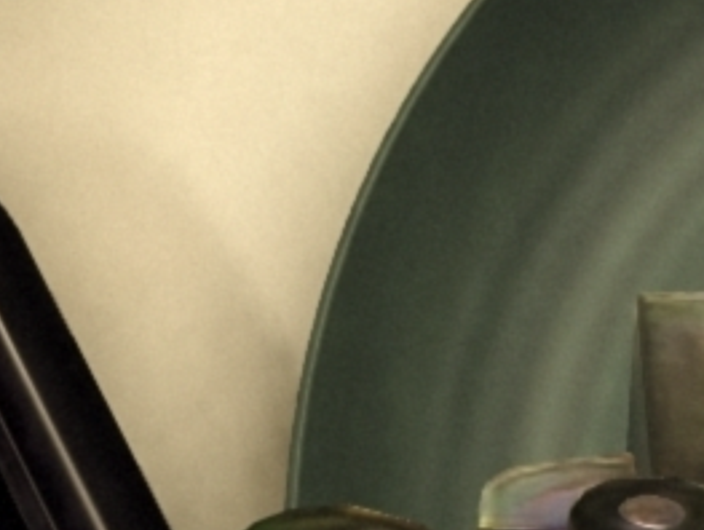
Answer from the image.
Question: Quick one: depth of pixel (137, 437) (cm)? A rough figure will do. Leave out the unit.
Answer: 30

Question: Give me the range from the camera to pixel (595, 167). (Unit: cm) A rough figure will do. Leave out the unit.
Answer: 29

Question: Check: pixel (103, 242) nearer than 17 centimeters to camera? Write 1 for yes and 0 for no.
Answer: 0

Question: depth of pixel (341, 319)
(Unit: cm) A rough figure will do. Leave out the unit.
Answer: 27

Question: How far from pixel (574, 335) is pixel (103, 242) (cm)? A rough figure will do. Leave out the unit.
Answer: 7

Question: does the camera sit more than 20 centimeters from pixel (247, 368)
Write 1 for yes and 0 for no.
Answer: 1

